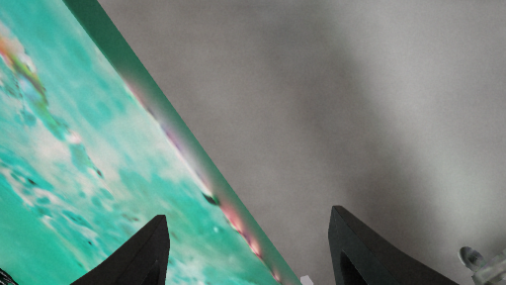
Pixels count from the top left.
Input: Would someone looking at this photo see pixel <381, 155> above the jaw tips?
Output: Yes.
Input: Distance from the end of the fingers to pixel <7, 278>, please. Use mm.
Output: I estimate 414 mm.
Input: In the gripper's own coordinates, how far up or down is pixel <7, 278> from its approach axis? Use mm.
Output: Go 250 mm down.
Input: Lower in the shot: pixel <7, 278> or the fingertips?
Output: Pixel <7, 278> is lower in the shot.
